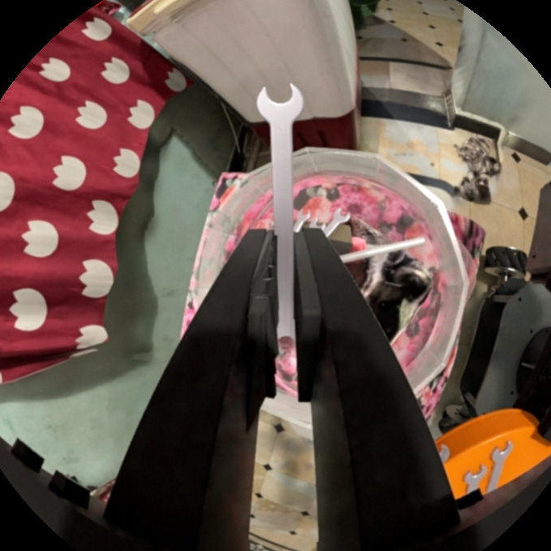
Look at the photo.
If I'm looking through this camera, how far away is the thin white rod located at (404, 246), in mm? 126
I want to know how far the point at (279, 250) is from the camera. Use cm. 7.7
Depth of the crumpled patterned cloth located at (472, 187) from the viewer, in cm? 64.9
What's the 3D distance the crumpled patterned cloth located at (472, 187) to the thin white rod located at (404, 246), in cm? 95.2
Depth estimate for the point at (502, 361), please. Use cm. 38.0
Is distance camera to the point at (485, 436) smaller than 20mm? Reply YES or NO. NO
